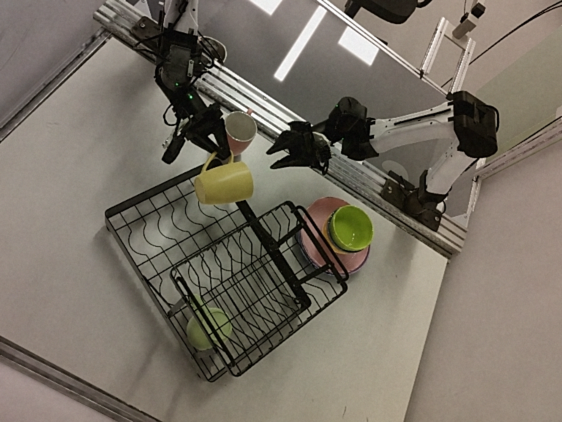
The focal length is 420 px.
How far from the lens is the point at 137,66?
106.9 centimetres

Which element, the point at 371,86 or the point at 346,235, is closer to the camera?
the point at 346,235

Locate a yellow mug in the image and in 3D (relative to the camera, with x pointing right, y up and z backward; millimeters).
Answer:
(227, 186), at (-107, 49, -831)

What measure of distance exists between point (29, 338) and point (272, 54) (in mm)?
956

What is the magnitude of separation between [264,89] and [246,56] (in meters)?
0.117

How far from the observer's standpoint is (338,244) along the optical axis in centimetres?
98.9

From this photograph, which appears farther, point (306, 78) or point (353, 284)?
point (306, 78)

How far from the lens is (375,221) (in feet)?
3.858

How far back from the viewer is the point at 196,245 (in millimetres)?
965

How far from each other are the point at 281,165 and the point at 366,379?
0.554m

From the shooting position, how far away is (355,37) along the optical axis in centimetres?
141.0

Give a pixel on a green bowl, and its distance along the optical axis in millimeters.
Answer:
(348, 236), 1046 millimeters

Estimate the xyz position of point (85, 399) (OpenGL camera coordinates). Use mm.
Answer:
(-373, -361, -802)

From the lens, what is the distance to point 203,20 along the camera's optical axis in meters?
1.200

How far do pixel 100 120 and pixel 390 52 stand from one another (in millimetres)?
990

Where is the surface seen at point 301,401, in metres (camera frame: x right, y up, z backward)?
(0.046, -0.424, -0.931)

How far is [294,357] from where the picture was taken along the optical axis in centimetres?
95.9

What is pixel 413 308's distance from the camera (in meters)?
1.123

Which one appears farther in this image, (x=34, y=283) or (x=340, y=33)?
(x=340, y=33)
